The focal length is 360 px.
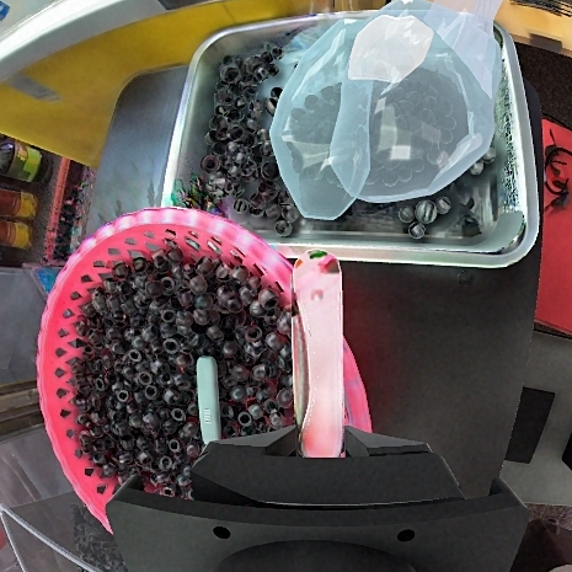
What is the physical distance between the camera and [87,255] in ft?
0.891

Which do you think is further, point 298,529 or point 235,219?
point 235,219

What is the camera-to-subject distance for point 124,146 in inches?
14.96

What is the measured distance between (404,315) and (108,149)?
0.388 m

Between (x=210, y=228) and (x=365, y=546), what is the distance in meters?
0.200

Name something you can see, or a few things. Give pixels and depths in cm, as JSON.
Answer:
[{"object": "translucent plastic bag", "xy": [381, 134], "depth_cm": 22.5}, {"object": "pink basket", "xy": [226, 234], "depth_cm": 22.3}]

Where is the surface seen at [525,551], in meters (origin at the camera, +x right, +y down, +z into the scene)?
(0.678, 0.805, 0.682)

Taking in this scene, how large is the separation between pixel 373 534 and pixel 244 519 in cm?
2.8

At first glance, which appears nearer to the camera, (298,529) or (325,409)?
(298,529)

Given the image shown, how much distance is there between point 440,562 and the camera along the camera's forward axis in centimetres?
6.1

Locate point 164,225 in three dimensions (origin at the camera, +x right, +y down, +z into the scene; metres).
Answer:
(-0.090, -0.043, 0.251)

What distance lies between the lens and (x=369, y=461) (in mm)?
86

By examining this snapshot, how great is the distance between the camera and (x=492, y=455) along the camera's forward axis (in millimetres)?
257

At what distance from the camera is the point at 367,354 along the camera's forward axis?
0.294 m

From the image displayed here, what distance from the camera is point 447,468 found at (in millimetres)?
79

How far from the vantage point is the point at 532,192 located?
0.689ft

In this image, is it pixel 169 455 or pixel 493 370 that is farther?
pixel 169 455

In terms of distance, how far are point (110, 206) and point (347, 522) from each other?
41.3 cm
